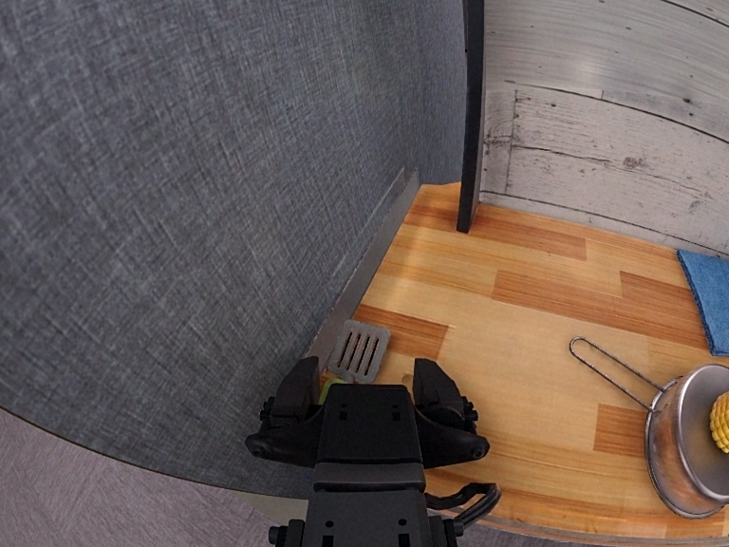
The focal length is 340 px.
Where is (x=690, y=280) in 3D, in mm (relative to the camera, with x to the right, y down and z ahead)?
(282, 6, 199)

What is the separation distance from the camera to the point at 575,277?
23.0 centimetres

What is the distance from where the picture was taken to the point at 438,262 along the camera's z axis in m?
0.262

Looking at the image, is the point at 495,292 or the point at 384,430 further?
the point at 495,292

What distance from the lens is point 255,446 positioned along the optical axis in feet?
0.401

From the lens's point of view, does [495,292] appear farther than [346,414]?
Yes

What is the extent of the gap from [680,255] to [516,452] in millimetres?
241

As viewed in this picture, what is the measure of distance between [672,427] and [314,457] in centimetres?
18.9

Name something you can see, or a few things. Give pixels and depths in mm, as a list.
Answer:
- silver metal pan [682,451]: 106 mm

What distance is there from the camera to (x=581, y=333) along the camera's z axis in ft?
0.650

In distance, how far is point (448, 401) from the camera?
0.137m

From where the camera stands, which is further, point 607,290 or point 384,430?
point 607,290

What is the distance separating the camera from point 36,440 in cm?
75.5

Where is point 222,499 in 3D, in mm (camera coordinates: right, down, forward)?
(-346, 549, 654)

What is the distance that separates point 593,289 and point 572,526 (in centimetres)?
17.0

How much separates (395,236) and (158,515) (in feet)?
3.047

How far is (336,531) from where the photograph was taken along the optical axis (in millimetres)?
60

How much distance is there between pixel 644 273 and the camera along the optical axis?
0.219 meters
